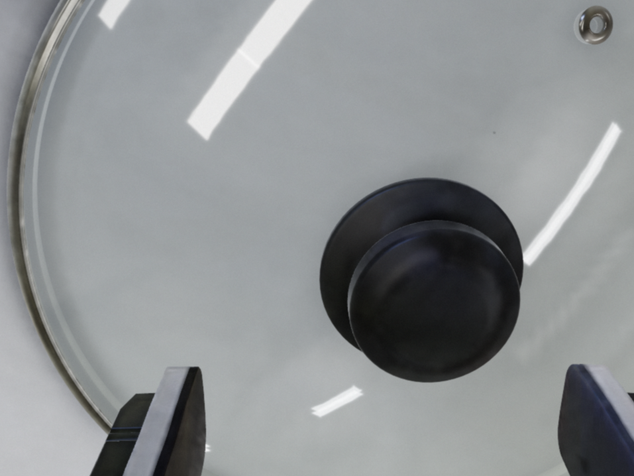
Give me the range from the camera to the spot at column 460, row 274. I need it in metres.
0.179m
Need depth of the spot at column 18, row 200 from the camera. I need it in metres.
0.214m
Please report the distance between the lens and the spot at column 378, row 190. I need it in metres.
0.196m
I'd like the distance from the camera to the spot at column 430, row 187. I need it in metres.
0.195m
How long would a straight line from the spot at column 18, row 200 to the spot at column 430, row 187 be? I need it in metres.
0.122m
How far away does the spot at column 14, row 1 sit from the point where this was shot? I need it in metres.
0.205m
